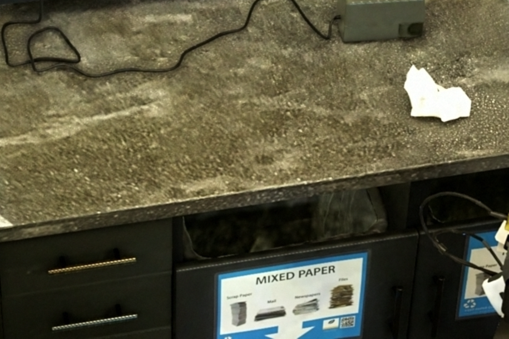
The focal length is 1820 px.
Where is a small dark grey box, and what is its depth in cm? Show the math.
Location: (391, 10)
Endpoints: (336, 11), (424, 6)
Span in the image = sqrt((424 - 336)**2 + (11 - 6)**2) = 88 px
True span ~ 17.3 cm
Distance = focal length * true span / span in the image = 1820 * 17.3 / 88 = 357.8 cm
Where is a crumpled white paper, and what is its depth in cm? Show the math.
Location: (431, 100)
Endpoints: (405, 88), (471, 101)
Span in the image = sqrt((471 - 405)**2 + (101 - 88)**2) = 67 px
True span ~ 12.7 cm
Distance = focal length * true span / span in the image = 1820 * 12.7 / 67 = 345.0 cm
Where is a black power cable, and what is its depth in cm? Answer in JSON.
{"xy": [119, 70], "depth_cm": 338.6}
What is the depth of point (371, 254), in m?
3.32
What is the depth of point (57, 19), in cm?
351.8
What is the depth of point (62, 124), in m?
3.27
